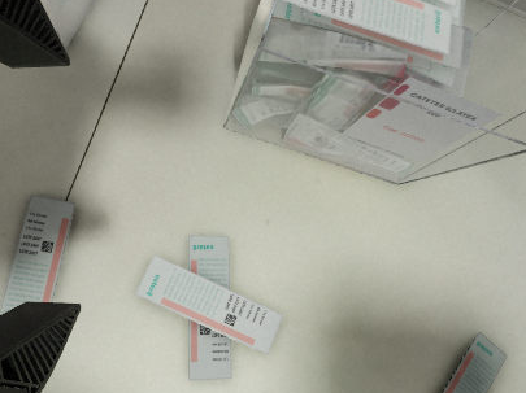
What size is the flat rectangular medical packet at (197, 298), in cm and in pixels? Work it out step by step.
Physical size ≈ 12.3 cm
Edge pixels: (144, 274), (275, 335)
Size in the image = sqrt((275 - 144)^2 + (335 - 274)^2) = 145 px
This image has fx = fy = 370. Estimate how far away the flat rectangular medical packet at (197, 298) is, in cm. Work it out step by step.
Depth = focal length * physical size / size in the image = 370 * 12.3 / 145 = 31.4 cm
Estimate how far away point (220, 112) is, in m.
0.369
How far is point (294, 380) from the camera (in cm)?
33.1
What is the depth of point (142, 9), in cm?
37.6
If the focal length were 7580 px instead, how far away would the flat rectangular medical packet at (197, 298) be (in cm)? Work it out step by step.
Depth = focal length * physical size / size in the image = 7580 * 12.3 / 145 = 643.0 cm
